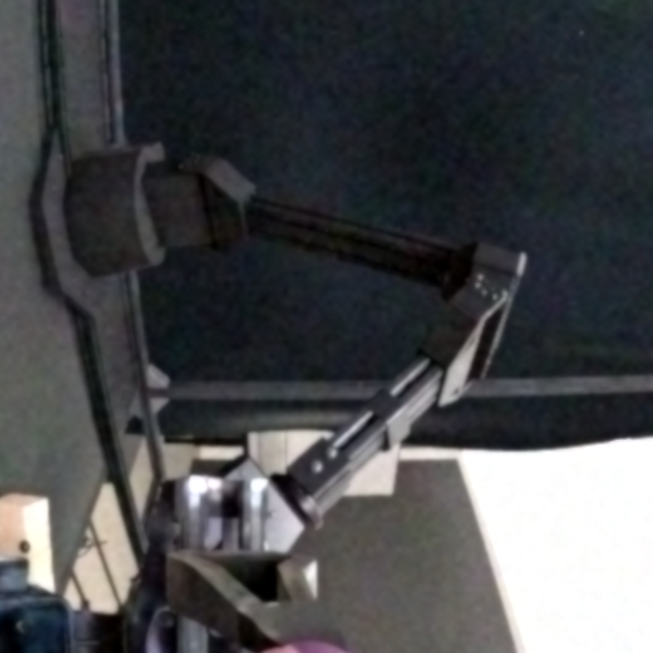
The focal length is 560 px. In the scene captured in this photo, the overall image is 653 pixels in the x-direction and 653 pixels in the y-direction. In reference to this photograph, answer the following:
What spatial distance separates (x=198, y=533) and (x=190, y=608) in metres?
0.04

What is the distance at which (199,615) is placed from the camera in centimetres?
15.1

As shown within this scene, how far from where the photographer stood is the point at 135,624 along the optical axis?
19.6 cm

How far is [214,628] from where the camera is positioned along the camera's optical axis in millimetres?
145

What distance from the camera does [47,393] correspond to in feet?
1.60

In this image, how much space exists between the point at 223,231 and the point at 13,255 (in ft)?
0.68

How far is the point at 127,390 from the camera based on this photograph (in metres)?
0.76

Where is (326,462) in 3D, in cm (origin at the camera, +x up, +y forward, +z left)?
(-8.5, 34.0, 0.0)

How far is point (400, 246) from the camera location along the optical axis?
18.56 inches

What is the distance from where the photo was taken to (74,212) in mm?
480

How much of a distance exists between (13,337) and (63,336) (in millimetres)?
109

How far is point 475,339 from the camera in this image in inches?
15.34

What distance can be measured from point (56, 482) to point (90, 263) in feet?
0.73

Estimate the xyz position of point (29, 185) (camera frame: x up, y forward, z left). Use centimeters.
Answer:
(12.8, 43.8, 26.2)

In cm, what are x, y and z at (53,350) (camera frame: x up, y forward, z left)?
(-2.2, 50.4, 26.8)

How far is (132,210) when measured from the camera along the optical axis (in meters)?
0.49

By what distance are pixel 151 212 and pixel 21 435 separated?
0.25 m
